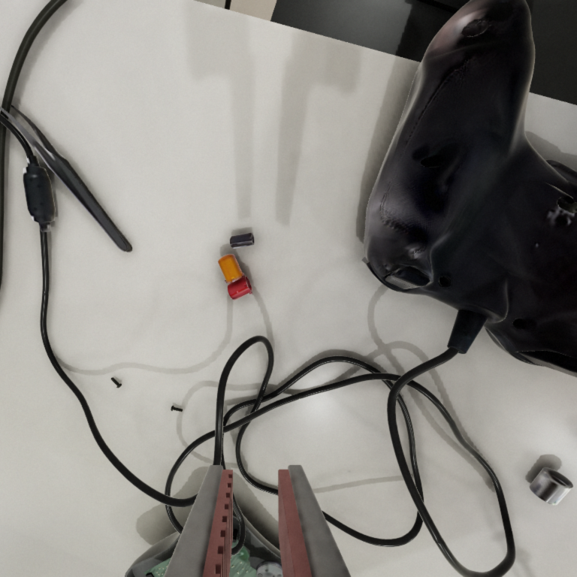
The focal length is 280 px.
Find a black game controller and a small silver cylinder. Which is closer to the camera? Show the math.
Black game controller: at (459, 212), depth ≈ 10.8 cm
Small silver cylinder: at (557, 486), depth ≈ 16.6 cm
Depths: 10.8 < 16.6
Answer: black game controller
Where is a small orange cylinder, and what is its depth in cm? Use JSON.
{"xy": [231, 273], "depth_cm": 16.4}
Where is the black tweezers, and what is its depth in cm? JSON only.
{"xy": [56, 166], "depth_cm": 16.5}
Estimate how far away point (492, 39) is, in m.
0.091
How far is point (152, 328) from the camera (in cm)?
19.5
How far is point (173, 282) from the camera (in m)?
0.183
